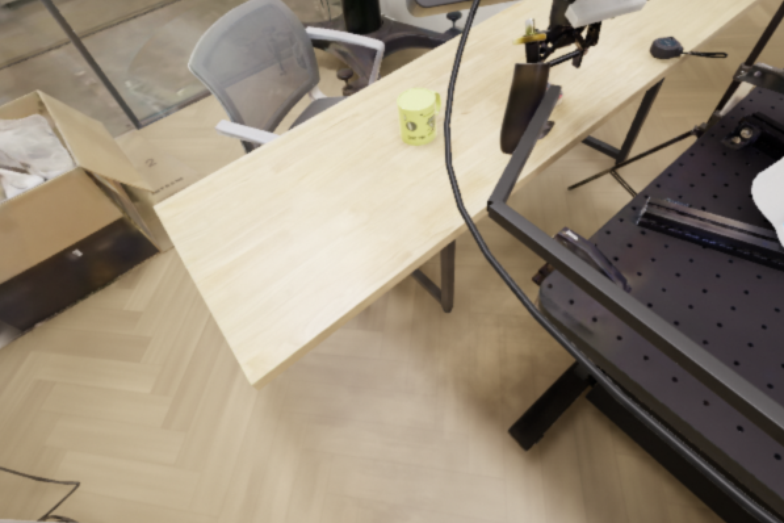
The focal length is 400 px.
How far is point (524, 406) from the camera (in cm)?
114.7
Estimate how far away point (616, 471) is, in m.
1.02
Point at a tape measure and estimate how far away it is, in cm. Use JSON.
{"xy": [675, 47], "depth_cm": 94.0}
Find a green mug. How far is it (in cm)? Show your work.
Location: (416, 114)
Edge pixels: (418, 88), (418, 145)
Size in pixels = 145 - 88 = 57 px
True size ~ 12.3 cm
Distance = focal length * true size / size in pixels = 400 * 12.3 / 57 = 86.3 cm
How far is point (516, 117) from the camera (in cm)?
31.3
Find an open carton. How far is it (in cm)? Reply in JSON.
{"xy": [29, 188], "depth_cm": 130.7}
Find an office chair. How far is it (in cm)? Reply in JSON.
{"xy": [275, 66], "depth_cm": 127.0}
